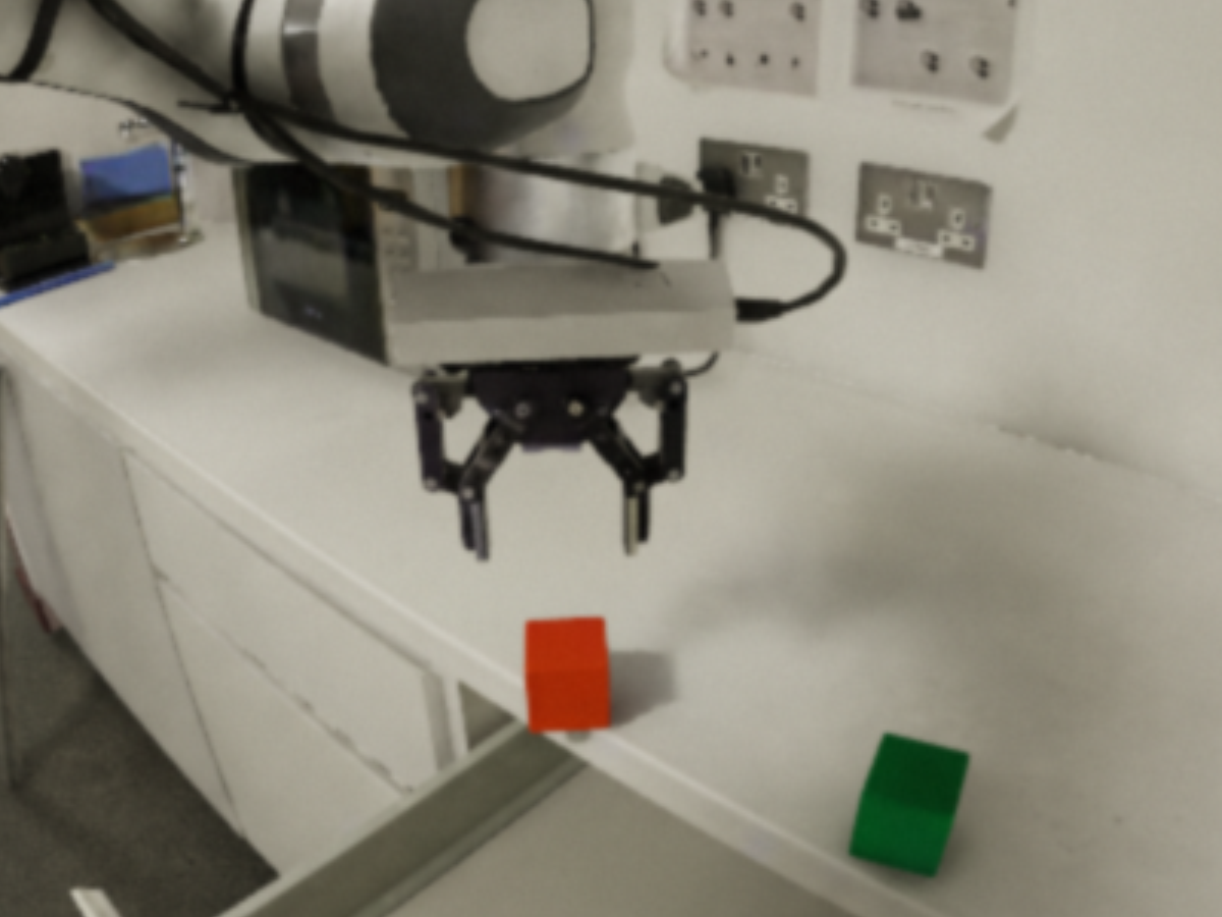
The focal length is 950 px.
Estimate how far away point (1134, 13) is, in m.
0.684
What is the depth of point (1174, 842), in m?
0.446
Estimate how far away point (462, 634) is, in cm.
64.0
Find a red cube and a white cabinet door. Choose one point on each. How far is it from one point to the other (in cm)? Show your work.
Red cube: at (578, 658), depth ≈ 54.0 cm
White cabinet door: at (99, 493), depth ≈ 118.3 cm
Offset in the image plane ≈ 70.7 cm
Depth offset = 118.3 − 54.0 = 64.3 cm
Straight-line distance = √(offset in the image plane² + depth offset²) = √(70.7² + 64.3²) = 95.6 cm
